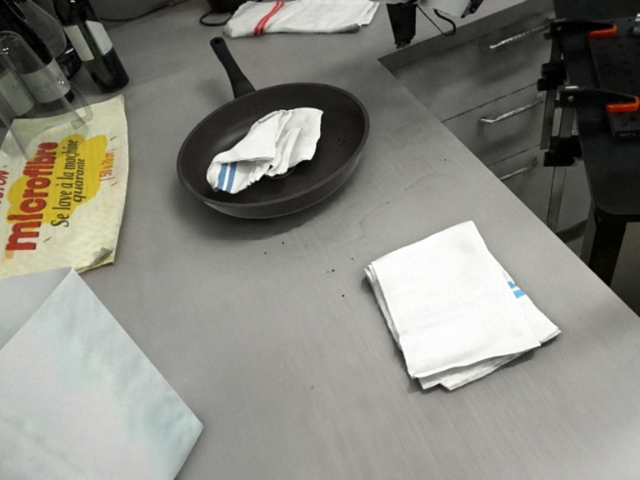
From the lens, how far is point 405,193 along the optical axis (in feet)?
2.646

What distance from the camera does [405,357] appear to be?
610mm

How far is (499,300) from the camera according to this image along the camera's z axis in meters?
0.627

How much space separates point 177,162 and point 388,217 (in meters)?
0.351

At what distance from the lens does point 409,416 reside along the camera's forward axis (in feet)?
1.892

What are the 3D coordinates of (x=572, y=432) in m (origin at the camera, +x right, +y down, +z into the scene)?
(0.243, 0.186, 0.531)

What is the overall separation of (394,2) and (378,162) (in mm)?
238

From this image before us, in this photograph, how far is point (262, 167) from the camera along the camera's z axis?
2.747 ft

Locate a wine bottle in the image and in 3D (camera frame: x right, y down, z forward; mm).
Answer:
[111,73], at (-452, -360, 1194)

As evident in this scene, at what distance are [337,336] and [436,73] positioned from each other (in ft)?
2.454

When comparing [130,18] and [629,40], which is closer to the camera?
[629,40]

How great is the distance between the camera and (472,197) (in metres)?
0.772

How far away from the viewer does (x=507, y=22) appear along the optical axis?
1134mm

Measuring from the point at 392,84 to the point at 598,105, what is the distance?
356 mm

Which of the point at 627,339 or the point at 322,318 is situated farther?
the point at 322,318

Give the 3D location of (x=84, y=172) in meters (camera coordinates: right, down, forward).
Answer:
(-0.432, -0.125, 1.013)

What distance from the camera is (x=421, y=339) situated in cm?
61.6

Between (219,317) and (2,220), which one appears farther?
(2,220)
